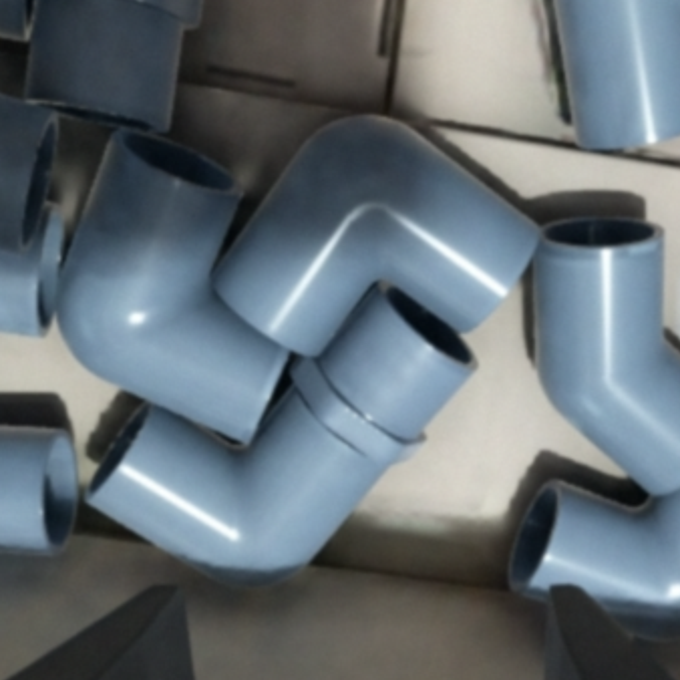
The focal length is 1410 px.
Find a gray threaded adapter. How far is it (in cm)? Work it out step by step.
Location: (89, 19)
Endpoints: (36, 2), (200, 6)
Span in pixels = √((200 − 36)² + (6 − 2)²) = 164 px
Actual span ≈ 2.9 cm
Depth = focal length × actual span / span in pixels = 1410 × 2.9 / 164 = 24.9 cm
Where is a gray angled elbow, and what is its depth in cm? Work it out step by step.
Location: (612, 318)
Endpoints: (566, 219), (675, 490)
Span in pixels = √((675 − 566)² + (490 − 219)²) = 292 px
Actual span ≈ 5.9 cm
Depth = focal length × actual span / span in pixels = 1410 × 5.9 / 292 = 28.5 cm
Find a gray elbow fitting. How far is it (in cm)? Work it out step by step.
Location: (312, 240)
Endpoints: (303, 355), (450, 159)
Span in pixels = √((450 − 303)² + (355 − 159)²) = 245 px
Actual span ≈ 4.6 cm
Depth = focal length × actual span / span in pixels = 1410 × 4.6 / 245 = 26.5 cm
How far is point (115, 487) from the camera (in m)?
0.277
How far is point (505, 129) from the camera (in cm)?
28.6
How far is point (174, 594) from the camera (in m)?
0.127
